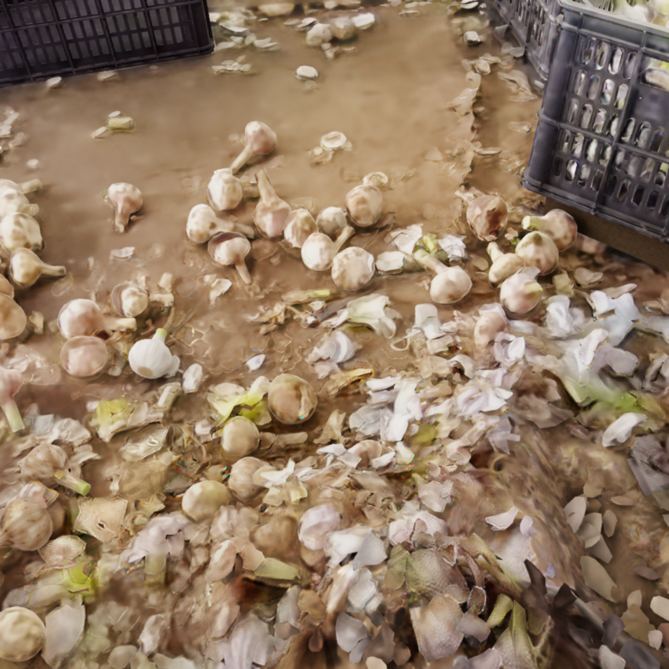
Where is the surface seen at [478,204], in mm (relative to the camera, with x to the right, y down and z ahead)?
(181, -164, 987)

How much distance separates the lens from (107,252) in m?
1.049

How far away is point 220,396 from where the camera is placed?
0.843 meters

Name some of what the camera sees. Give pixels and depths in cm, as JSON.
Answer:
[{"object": "garlic bulb", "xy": [317, 534], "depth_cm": 68.0}, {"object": "black plastic crate", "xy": [570, 44], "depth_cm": 85.6}]

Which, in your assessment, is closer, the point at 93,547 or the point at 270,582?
the point at 270,582

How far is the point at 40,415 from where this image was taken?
2.869 ft

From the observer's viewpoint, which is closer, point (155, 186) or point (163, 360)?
point (163, 360)

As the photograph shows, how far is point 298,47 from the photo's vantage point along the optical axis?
1.382 meters

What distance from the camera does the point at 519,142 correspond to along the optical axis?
1157 millimetres

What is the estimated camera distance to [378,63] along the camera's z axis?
1329 millimetres

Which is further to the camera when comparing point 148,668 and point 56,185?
point 56,185

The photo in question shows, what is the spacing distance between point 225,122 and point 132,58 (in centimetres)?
26.3

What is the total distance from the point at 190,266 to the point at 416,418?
397 mm

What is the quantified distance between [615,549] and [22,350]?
69.2 cm

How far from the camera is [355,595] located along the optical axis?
0.604 m

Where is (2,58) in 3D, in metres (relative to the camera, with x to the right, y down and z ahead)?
(-0.559, -0.465, 1.320)

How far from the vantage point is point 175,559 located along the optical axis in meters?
0.732

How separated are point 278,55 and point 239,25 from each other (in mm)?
141
